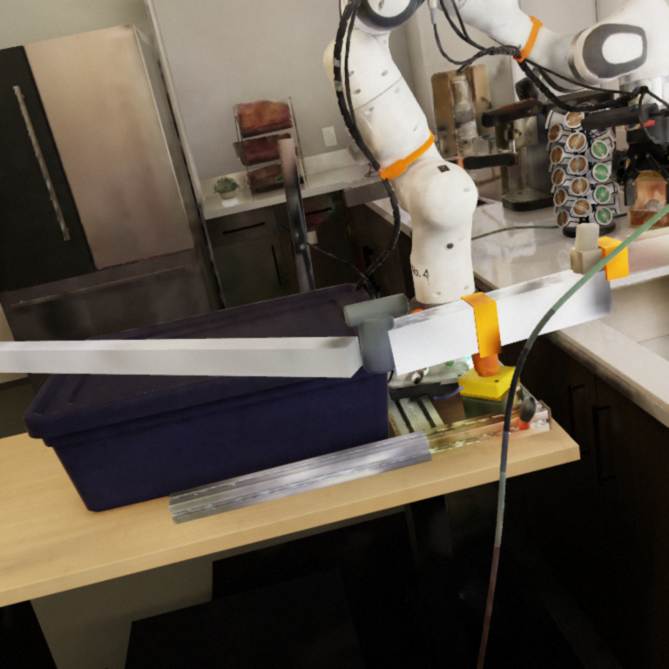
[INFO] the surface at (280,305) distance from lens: 1.47 m
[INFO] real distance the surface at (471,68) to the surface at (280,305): 1.74 m
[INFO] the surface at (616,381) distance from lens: 1.20 m
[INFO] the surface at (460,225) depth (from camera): 1.18 m
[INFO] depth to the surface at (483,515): 2.30 m
